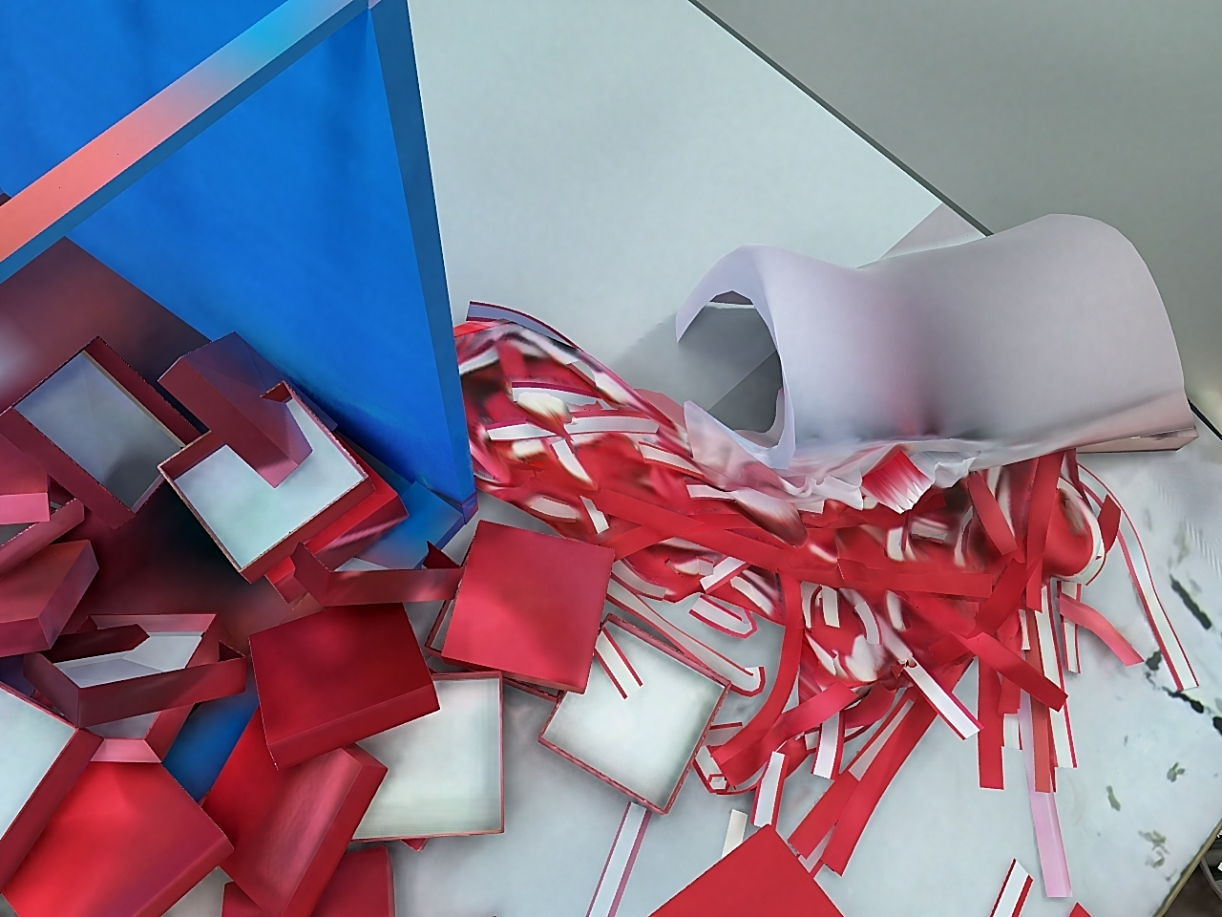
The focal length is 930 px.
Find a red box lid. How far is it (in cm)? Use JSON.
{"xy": [637, 759], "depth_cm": 57.9}
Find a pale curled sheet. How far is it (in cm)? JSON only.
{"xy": [978, 322], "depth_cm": 59.3}
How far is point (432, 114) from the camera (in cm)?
77.0
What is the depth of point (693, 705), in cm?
59.5
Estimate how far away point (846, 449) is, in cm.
51.7
